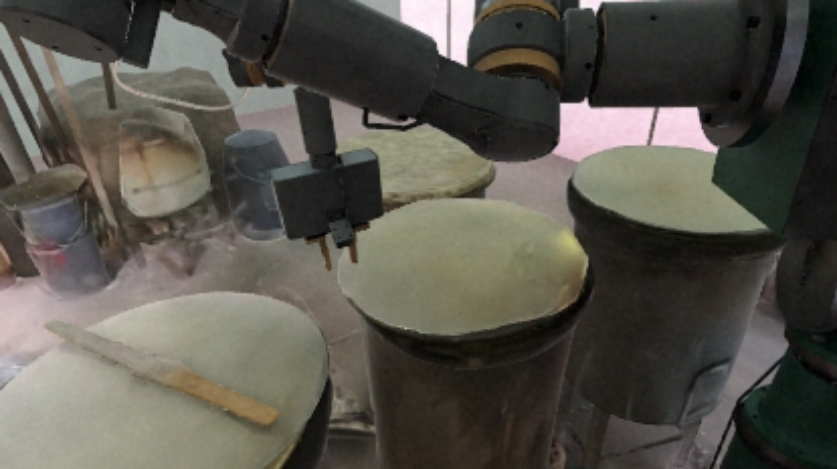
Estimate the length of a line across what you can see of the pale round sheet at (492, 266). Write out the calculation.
True size: about 38.9 cm
Edges: (337, 266), (587, 266)
Apparent size = 587 - 337 = 250 px
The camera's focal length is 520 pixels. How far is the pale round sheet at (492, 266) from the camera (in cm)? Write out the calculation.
Distance = focal length * true size / apparent size = 520 * 38.9 / 250 = 80.9 cm
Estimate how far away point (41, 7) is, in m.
0.284
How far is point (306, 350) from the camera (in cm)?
66.4
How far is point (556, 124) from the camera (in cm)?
46.6
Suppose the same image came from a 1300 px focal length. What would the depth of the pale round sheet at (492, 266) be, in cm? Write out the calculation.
Distance = focal length * true size / apparent size = 1300 * 38.9 / 250 = 202.3 cm
